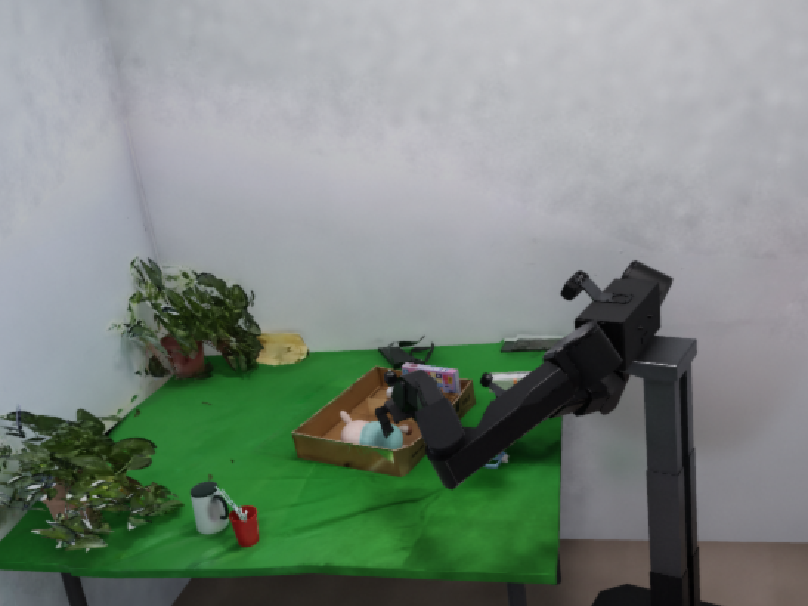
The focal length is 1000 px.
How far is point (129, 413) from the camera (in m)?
3.251
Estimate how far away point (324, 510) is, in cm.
255.1
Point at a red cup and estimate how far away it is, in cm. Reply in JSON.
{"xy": [242, 534], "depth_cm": 243.7}
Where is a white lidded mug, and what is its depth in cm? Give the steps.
Location: (216, 518)
Endpoints: (205, 482), (215, 533)
Span in pixels = √((215 − 205)² + (533 − 482)²) = 52 px
Actual span ≈ 13.0 cm
Depth = focal length × actual span / span in pixels = 1000 × 13.0 / 52 = 250.0 cm
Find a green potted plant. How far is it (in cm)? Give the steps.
Location: (80, 463)
Endpoints: (19, 466), (184, 505)
Span in pixels = √((184 − 19)² + (505 − 466)²) = 170 px
Actual span ≈ 43.3 cm
Depth = focal length × actual span / span in pixels = 1000 × 43.3 / 170 = 254.7 cm
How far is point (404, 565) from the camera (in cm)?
229.2
